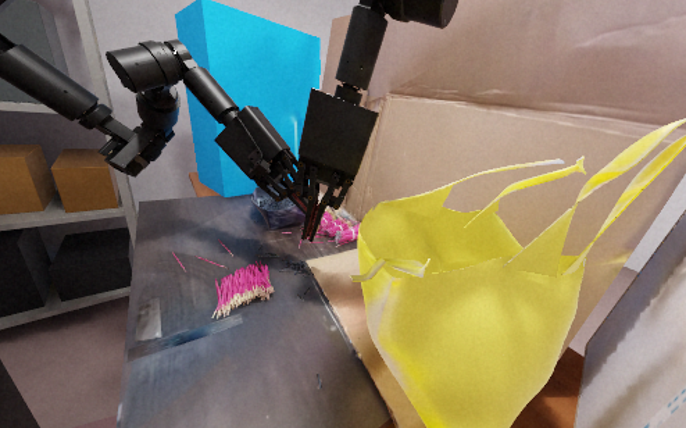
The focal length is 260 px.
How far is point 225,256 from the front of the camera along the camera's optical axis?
647mm

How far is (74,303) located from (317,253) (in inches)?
52.59

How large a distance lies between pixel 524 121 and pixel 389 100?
1.296 feet

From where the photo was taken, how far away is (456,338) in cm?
21.9

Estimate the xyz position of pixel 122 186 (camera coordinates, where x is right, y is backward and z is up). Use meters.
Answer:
(-0.900, -1.251, 0.115)

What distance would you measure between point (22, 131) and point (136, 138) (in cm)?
128.6

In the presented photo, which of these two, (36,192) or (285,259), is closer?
(285,259)

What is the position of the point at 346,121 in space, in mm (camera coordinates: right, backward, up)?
(12, -358, 126)

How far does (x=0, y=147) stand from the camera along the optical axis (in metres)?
1.228

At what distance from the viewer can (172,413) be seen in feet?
1.130

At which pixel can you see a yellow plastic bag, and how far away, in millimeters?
(477,310), 221 millimeters

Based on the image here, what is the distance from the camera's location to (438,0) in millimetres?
260

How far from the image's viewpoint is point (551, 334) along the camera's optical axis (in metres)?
0.233

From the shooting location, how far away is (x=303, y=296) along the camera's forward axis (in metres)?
0.536

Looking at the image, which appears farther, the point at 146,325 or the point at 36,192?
the point at 36,192

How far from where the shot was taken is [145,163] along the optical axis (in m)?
0.719

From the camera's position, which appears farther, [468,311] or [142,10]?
[142,10]

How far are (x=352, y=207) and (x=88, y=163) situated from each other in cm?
116.1
